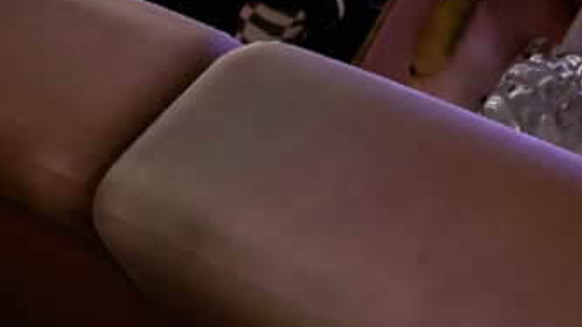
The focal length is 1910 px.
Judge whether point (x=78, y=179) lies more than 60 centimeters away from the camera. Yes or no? Yes.
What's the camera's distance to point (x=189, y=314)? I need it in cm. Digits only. 98.5
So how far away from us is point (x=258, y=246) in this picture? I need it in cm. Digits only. 90.2
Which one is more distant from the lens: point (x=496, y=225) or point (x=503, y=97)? point (x=503, y=97)
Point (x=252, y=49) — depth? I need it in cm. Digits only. 99.7
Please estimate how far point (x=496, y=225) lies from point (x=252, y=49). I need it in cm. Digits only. 18.3
